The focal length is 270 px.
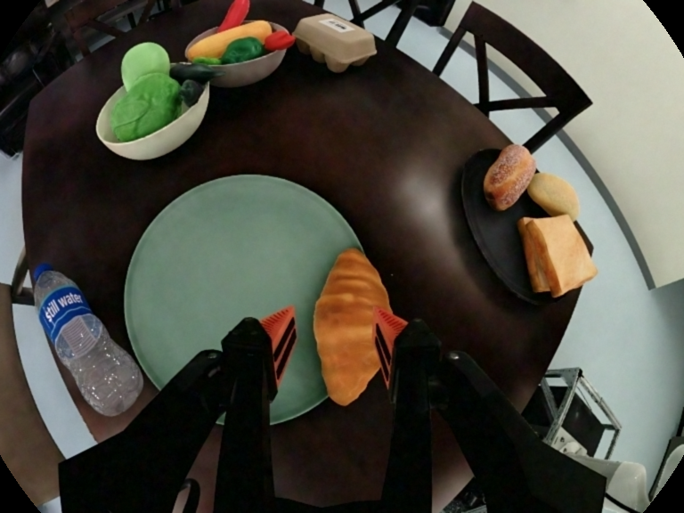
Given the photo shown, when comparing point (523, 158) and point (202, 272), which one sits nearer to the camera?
point (202, 272)

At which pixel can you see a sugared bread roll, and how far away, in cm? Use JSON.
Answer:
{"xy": [508, 183], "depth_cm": 31.0}

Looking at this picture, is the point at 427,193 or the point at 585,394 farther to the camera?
the point at 585,394

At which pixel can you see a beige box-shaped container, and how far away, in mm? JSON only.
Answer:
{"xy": [338, 48], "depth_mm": 348}

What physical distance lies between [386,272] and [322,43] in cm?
38.6

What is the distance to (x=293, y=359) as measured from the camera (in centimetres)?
24.7

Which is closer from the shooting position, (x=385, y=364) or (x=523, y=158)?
(x=385, y=364)

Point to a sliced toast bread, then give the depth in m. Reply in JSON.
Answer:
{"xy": [565, 248], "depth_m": 0.300}

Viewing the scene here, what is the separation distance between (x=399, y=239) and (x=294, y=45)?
44.3 centimetres

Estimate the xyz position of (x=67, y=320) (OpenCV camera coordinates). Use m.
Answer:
(-0.265, 0.062, 0.162)

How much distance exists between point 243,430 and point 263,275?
215mm

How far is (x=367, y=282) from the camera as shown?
23.4 centimetres

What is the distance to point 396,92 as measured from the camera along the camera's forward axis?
1.353 ft

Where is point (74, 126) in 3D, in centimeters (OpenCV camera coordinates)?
(-50.9, -24.8, 29.4)

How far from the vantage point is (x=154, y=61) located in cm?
22.7

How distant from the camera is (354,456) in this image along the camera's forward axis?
0.748 ft

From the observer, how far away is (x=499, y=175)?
0.31m

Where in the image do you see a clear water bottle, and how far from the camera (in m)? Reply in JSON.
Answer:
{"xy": [68, 328], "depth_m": 0.158}

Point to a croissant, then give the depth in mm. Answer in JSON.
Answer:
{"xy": [346, 362], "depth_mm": 213}

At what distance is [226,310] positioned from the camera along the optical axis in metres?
0.25

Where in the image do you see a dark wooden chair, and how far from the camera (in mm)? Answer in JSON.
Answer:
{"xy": [510, 39], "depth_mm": 444}

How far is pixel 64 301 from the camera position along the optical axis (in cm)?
17.0

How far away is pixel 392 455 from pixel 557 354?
168.3cm
